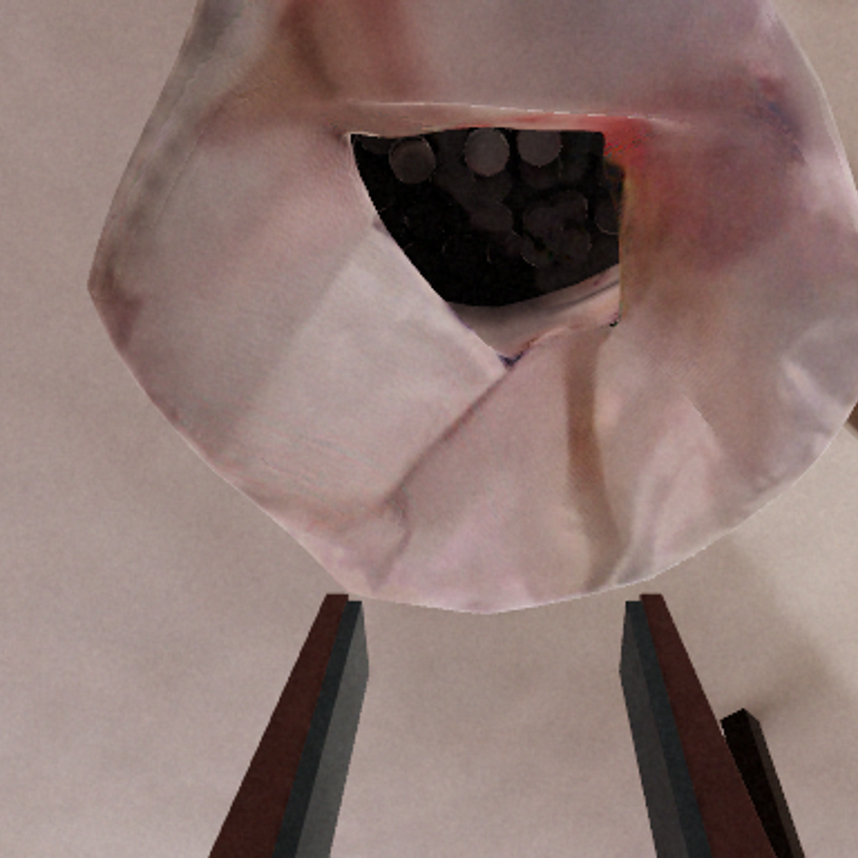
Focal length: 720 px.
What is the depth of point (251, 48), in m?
0.319
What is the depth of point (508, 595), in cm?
35.4
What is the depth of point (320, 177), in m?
0.345
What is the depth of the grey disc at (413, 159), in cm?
53.2
